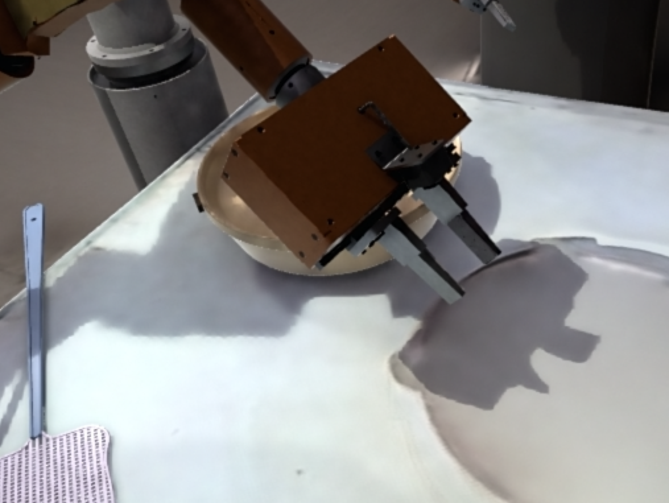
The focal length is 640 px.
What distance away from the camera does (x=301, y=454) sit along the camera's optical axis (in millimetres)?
458

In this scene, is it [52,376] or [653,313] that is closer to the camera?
[653,313]

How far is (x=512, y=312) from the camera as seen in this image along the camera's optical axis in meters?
0.527

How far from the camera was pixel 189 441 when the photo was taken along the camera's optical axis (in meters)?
0.484

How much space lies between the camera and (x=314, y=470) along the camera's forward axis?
1.466ft

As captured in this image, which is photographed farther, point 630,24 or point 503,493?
point 630,24

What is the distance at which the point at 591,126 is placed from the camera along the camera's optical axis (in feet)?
2.340

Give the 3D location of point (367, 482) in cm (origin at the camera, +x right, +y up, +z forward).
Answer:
(2.3, -16.0, 43.3)

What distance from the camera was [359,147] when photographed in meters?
0.409

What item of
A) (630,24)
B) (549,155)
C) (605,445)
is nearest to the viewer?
(605,445)

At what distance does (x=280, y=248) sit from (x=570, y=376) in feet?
0.841

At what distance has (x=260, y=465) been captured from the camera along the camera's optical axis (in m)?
0.458

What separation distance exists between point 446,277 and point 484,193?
10.51 inches

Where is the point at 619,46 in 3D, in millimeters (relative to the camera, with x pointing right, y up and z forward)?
(736, 527, 1636)

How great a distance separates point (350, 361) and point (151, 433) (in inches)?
6.44

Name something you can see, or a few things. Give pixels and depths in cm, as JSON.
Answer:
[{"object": "fly swatter", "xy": [33, 324], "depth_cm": 60.5}]

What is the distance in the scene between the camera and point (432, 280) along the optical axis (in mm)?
417

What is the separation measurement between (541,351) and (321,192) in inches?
9.10
